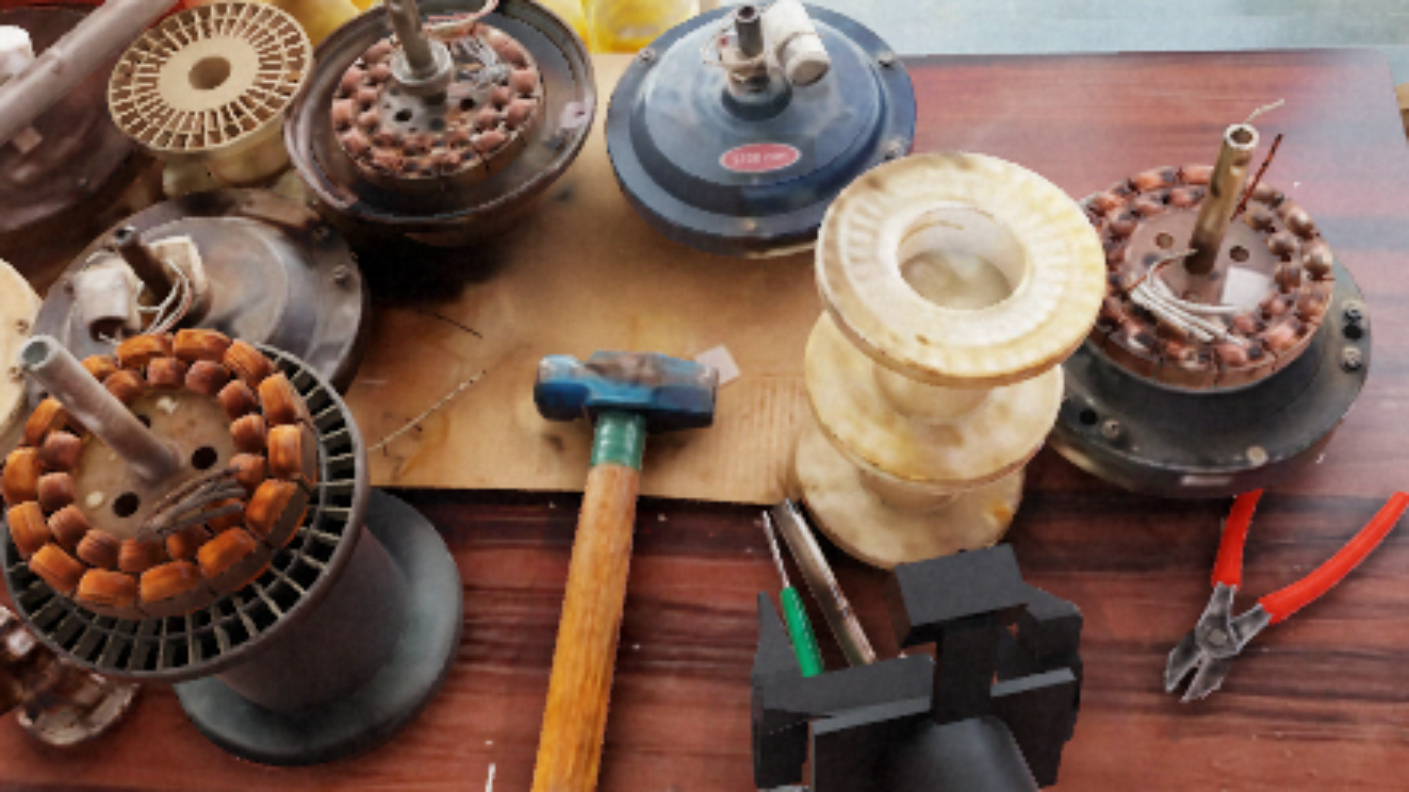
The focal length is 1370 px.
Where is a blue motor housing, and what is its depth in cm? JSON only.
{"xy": [854, 94], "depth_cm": 78.9}
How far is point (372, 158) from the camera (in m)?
0.768
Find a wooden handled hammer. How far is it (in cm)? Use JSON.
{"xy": [573, 723], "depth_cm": 66.8}
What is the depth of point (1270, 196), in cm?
69.4
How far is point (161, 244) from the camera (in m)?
0.721
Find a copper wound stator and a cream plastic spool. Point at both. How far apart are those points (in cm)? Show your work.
Copper wound stator: pixel (91, 557), depth ≈ 53.7 cm
Cream plastic spool: pixel (950, 378), depth ≈ 54.9 cm
Difference across the image ≈ 34.7 cm
Depth difference = 54.9 - 53.7 = 1.2 cm
Total distance = sqrt(difference across the image^2 + depth difference^2) = sqrt(34.7^2 + 1.2^2) = 34.7 cm
